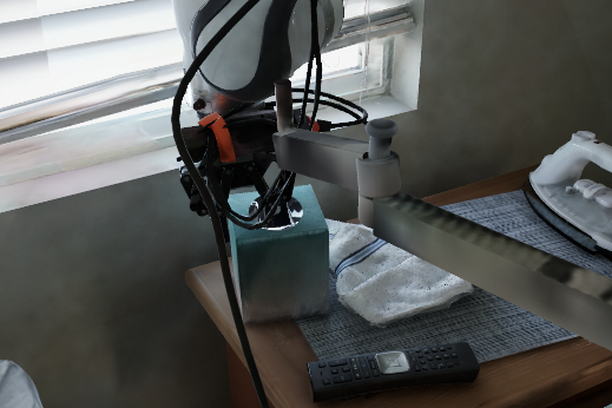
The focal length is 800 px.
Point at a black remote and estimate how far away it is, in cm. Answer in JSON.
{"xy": [351, 382], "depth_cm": 87.2}
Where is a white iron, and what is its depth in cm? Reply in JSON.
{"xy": [611, 225], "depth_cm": 106.8}
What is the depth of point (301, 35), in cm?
72.6
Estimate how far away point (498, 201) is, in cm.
122.9
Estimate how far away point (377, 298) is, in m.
0.983
